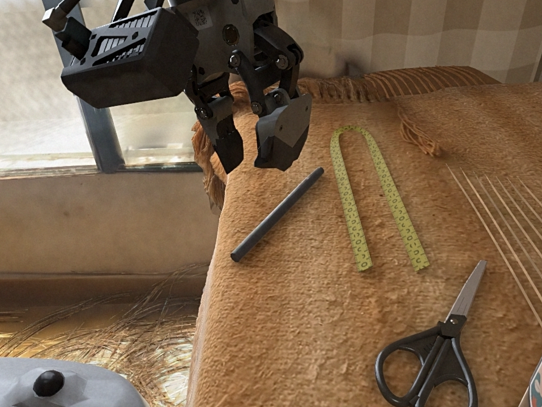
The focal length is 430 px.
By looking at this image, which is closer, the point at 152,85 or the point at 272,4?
the point at 152,85

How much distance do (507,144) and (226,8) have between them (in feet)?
1.438

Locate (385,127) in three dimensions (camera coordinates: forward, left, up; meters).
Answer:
(0.605, -0.162, 0.107)

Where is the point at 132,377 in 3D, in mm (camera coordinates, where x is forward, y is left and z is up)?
(1088, 352, -442)

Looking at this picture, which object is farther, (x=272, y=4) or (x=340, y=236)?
(x=340, y=236)

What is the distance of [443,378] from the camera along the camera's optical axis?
0.290 meters

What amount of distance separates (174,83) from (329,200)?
31.1 cm

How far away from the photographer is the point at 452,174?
1.649 ft

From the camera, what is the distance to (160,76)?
0.186m

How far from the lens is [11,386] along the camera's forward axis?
716mm

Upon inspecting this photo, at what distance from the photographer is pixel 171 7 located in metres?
0.194

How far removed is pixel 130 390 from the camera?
0.754 m

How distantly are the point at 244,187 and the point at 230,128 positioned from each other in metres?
0.172

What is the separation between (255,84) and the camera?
270mm

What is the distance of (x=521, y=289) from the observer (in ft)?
1.168

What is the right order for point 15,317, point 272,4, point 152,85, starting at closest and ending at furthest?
point 152,85, point 272,4, point 15,317

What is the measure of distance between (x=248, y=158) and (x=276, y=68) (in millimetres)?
274
